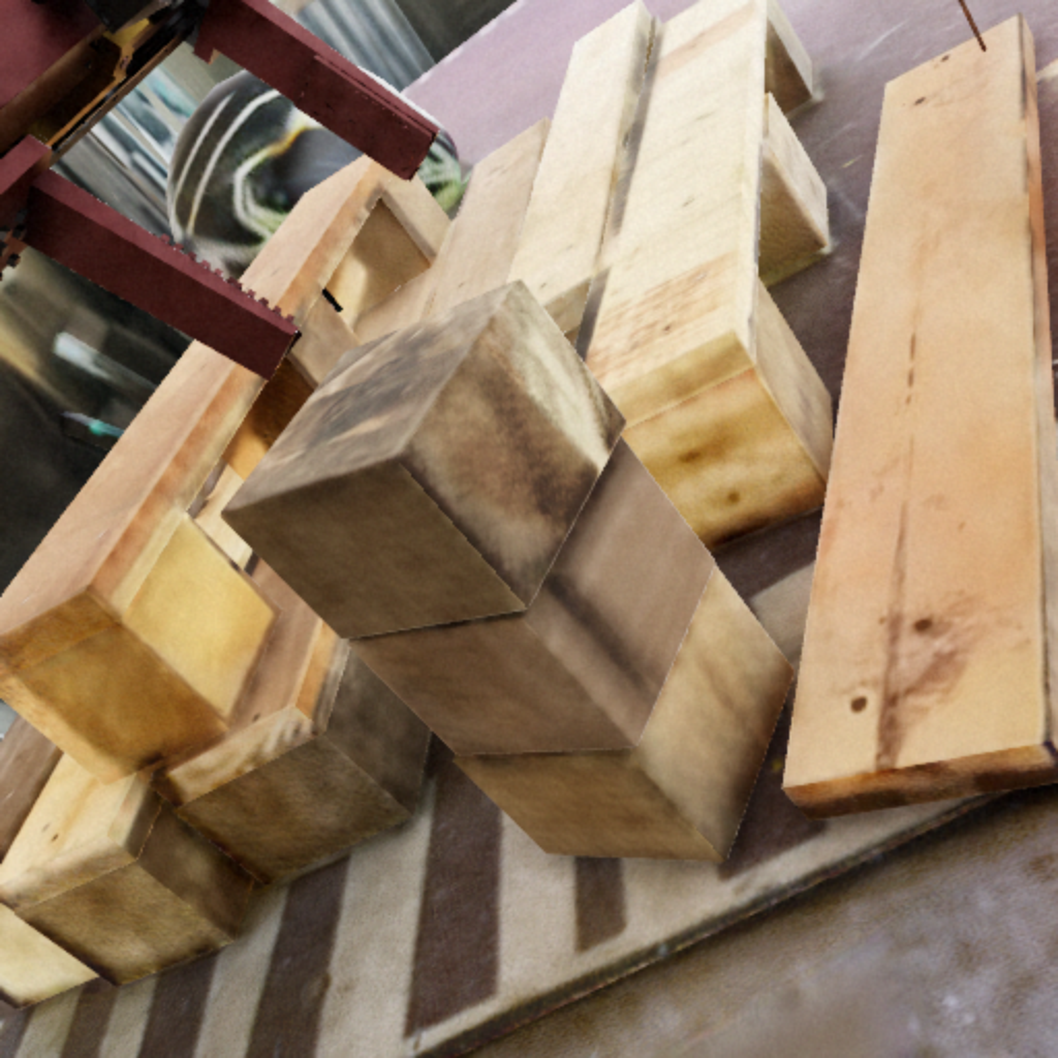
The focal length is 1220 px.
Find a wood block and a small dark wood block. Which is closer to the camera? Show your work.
Wood block: pixel (709, 678), depth ≈ 42.2 cm
Small dark wood block: pixel (443, 459), depth ≈ 34.0 cm
Depths: 34.0 < 42.2
Answer: small dark wood block
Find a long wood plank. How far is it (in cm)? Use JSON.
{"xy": [951, 573], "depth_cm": 42.1}
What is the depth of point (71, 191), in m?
0.313
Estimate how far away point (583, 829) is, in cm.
44.1
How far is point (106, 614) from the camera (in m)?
0.485
